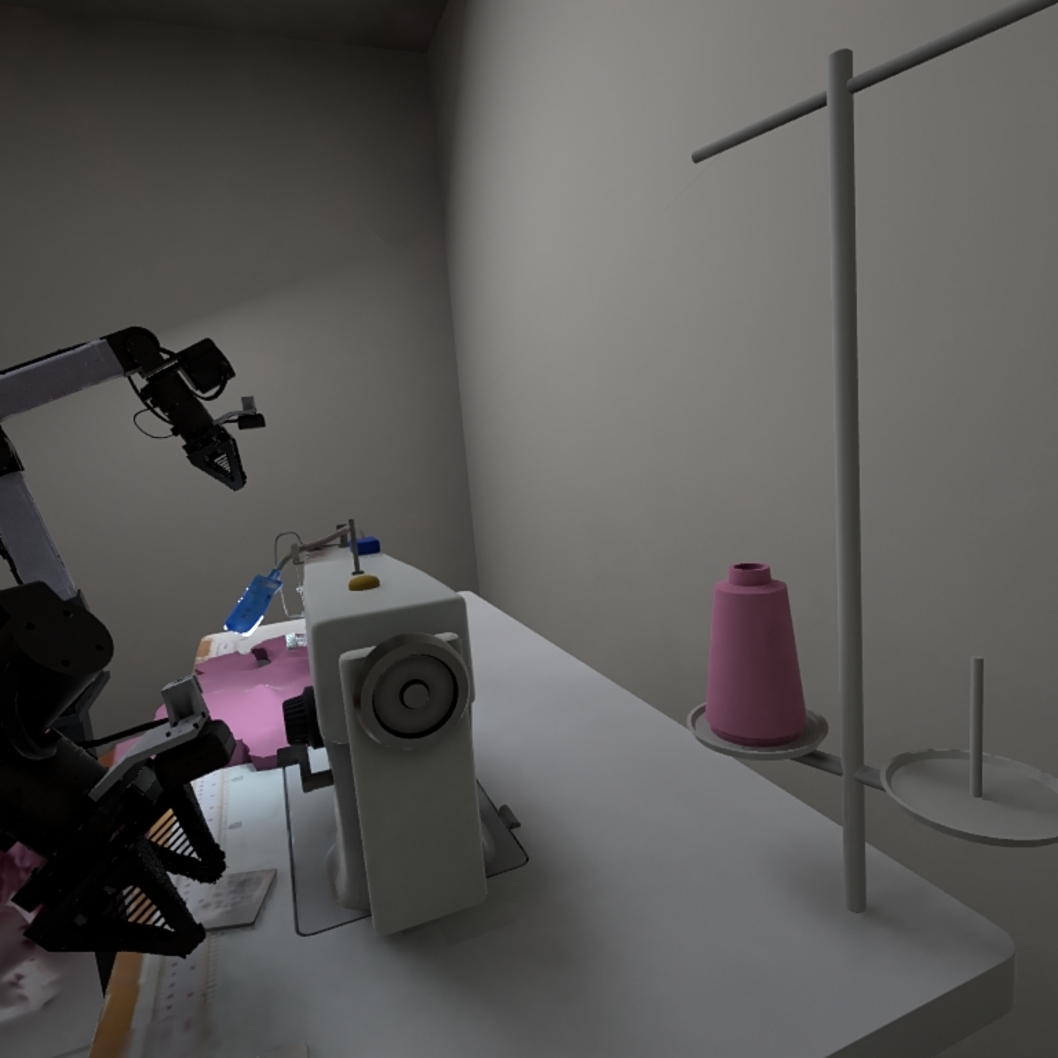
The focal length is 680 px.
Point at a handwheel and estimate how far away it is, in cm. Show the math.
Position in the image: (398, 690)
Edges: (352, 690), (469, 690)
Apparent size = 469 − 352 = 117 px
True size ≈ 7.5 cm
Depth = focal length × true size / apparent size = 680 × 7.5 / 117 = 43.6 cm
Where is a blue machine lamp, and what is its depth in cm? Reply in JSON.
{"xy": [258, 598], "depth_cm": 74.9}
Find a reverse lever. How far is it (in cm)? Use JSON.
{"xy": [316, 780], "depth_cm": 50.0}
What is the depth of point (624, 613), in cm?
189.0
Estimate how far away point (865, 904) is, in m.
0.464
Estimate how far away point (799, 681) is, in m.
0.484
